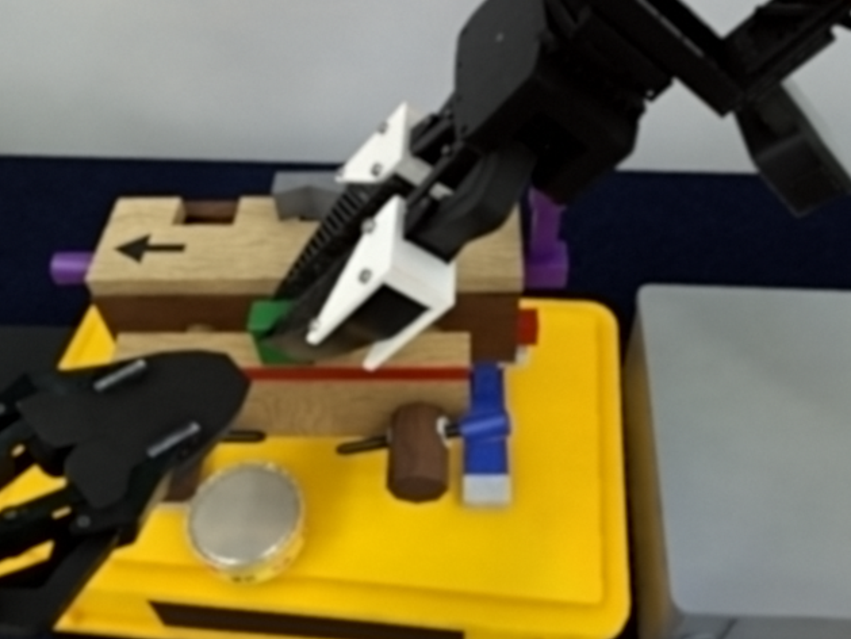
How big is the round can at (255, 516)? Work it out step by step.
True size ≈ 7.4 cm
Edge pixels: (200, 557), (298, 486)
Size in pixels = sqrt((298 - 200)^2 + (557 - 486)^2) = 121 px
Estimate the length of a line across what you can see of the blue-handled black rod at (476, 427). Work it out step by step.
True size ≈ 4.0 cm
Edge pixels: (444, 433), (512, 421)
Size in pixels = sqrt((512 - 444)^2 + (433 - 421)^2) = 69 px
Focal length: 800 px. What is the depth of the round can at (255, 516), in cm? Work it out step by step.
Depth = focal length * true size / size in pixels = 800 * 7.4 / 121 = 48.9 cm
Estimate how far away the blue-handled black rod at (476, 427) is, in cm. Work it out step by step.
Depth = focal length * true size / size in pixels = 800 * 4.0 / 69 = 46.4 cm
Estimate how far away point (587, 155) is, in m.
0.295
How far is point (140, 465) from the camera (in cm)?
30.3
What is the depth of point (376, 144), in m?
0.398
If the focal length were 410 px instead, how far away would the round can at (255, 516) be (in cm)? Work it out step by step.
Depth = focal length * true size / size in pixels = 410 * 7.4 / 121 = 25.1 cm
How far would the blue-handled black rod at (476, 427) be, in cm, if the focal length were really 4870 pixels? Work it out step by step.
Depth = focal length * true size / size in pixels = 4870 * 4.0 / 69 = 282.3 cm
